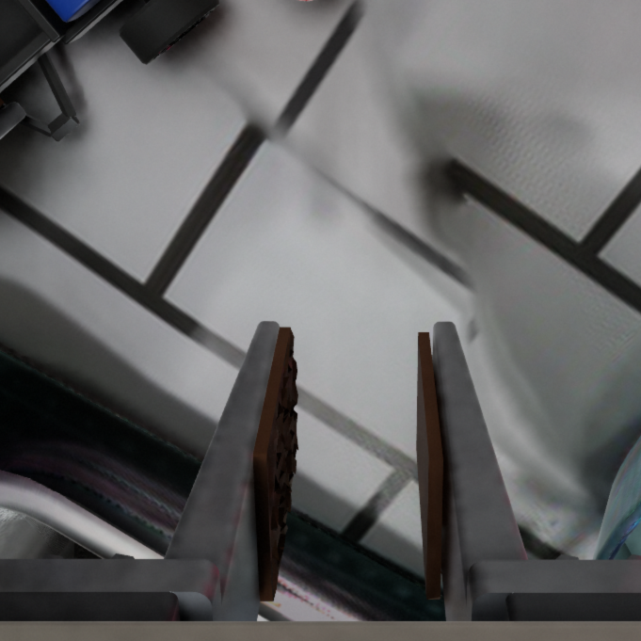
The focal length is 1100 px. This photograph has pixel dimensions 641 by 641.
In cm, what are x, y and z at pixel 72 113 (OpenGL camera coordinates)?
(-5.5, 4.6, -24.6)

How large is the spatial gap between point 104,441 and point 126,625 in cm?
18.4

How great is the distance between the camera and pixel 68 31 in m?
0.231

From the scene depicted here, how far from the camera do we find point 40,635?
0.105 meters

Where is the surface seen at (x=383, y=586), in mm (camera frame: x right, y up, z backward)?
(17, -71, -293)

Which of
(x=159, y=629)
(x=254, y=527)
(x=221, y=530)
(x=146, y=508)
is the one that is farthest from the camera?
(x=146, y=508)

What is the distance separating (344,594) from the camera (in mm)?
296

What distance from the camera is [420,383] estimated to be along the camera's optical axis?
0.187 meters

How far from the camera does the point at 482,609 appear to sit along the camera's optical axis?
11.6 centimetres

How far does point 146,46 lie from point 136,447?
108 mm

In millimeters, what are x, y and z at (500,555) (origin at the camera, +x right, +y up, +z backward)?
(21, -28, -130)

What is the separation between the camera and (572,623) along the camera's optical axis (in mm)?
105

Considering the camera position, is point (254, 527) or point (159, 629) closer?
point (159, 629)

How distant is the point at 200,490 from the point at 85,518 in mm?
121

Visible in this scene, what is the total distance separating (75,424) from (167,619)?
0.179 meters

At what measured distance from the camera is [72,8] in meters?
0.224

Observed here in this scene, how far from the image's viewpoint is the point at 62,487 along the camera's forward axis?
29.4 centimetres

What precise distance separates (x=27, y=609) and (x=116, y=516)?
0.183 m

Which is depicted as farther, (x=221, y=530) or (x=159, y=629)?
(x=221, y=530)

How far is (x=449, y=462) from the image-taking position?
0.503 ft

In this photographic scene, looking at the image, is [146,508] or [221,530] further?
[146,508]

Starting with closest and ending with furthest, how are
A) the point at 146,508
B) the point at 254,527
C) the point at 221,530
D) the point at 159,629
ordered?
the point at 159,629 → the point at 221,530 → the point at 254,527 → the point at 146,508
